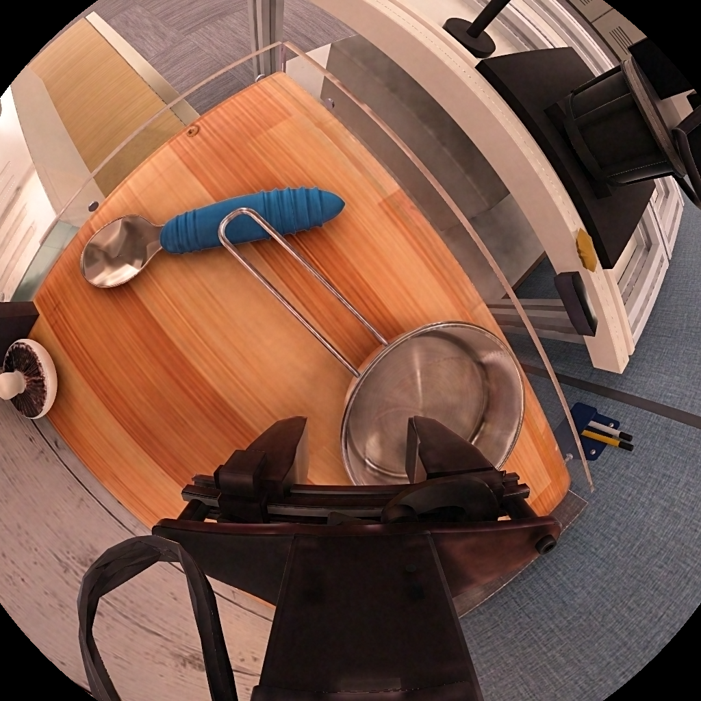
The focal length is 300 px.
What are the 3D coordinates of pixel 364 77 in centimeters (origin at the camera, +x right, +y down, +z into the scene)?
(2.0, -39.2, 29.9)

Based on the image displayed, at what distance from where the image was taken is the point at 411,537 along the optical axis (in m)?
0.049

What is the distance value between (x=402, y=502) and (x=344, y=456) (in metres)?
0.066

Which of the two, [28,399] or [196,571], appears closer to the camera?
[196,571]

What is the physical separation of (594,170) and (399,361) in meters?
0.217

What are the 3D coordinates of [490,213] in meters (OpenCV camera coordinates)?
(0.282, -0.275, 0.511)

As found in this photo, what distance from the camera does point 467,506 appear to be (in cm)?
6.0

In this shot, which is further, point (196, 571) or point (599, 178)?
point (599, 178)

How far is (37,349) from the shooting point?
3.78 inches

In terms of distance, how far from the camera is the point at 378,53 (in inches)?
11.10

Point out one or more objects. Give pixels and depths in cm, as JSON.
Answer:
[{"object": "spoon", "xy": [186, 234], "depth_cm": 11.3}, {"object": "silver metal vessel", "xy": [432, 384], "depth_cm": 15.8}]

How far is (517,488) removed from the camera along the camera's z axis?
7.0cm

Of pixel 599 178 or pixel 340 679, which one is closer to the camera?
pixel 340 679

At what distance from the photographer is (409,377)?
0.154 meters

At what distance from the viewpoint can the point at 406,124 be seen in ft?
1.093

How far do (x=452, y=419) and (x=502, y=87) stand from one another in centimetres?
24.7

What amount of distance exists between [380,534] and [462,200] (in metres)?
0.448

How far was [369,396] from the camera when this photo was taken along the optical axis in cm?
15.2
